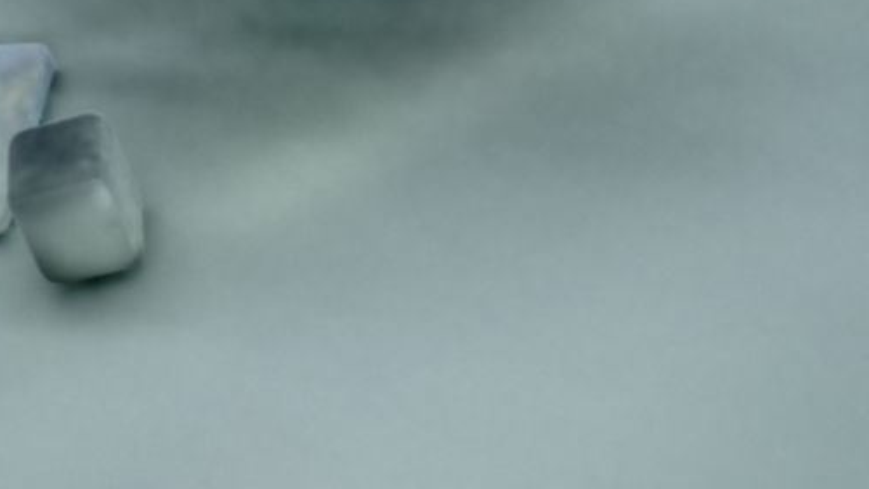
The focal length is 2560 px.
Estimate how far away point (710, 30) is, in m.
1.192
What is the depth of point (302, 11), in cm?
127.5
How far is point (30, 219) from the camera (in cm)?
114.2
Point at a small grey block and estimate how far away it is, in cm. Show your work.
Position in the image: (63, 228)
Endpoints: (53, 121), (95, 275)
Size in the image = √((95 − 53)² + (275 − 121)²) = 160 px
Physical size ≈ 7.3 cm
Distance = focal length × physical size / size in the image = 2560 × 7.3 / 160 = 116.8 cm
